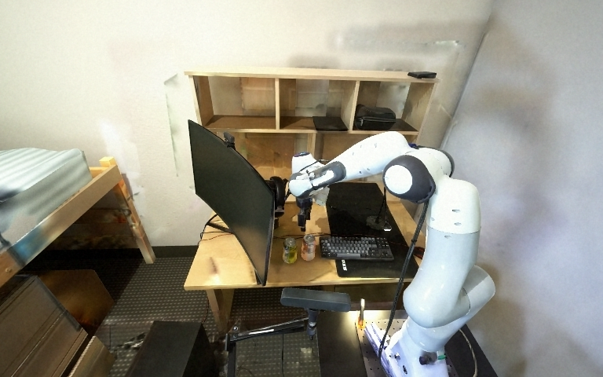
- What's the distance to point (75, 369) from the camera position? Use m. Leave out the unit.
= 1.15
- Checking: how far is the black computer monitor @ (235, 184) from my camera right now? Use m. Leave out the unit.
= 0.97
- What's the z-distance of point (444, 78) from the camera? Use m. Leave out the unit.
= 1.46
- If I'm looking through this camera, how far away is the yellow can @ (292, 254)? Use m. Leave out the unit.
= 1.10
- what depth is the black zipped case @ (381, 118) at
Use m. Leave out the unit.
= 1.26
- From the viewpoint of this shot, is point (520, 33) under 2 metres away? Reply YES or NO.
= YES
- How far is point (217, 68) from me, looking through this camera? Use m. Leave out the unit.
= 1.19
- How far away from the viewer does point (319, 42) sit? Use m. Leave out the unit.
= 1.31
